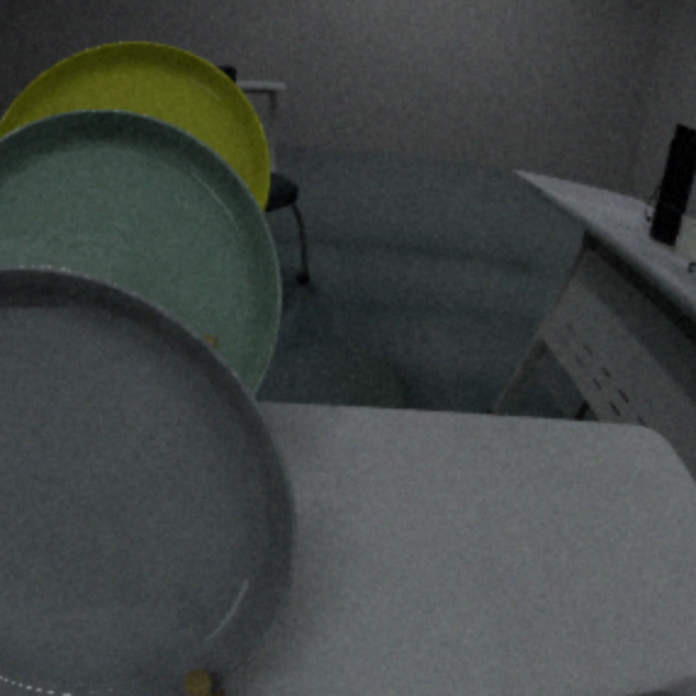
Measured point to point, the black cylinder at pixel x=672, y=191 and the spot at x=149, y=69 are 100.4 cm apart.
Judging by eye, the grey plate at pixel x=25, y=551 is 16.4 cm from the camera.
Taking depth into account, the spot at x=616, y=648 and the grey plate at pixel x=25, y=551 are 30.9 cm apart.
Checking the black cylinder at pixel x=672, y=191 against the spot at x=636, y=446, the farther from the camera turns out to be the black cylinder at pixel x=672, y=191.
